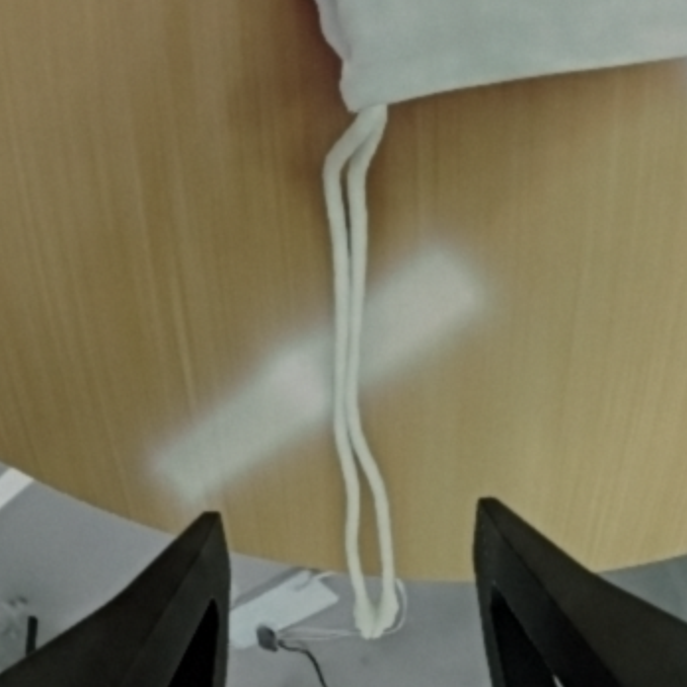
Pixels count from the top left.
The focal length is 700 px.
How much distance separates the camera from point <587, 656>, in inches?
Answer: 2.4
how far away is the white power strip at <283, 597> from the camera in this shot
(Unit: inches)
Answer: 47.2
Estimate the camera's range to point <376, 620>. (Unit: inches)
Answer: 8.0
Along the viewing direction, how far away is point <370, 482>, in inches?
Answer: 7.0
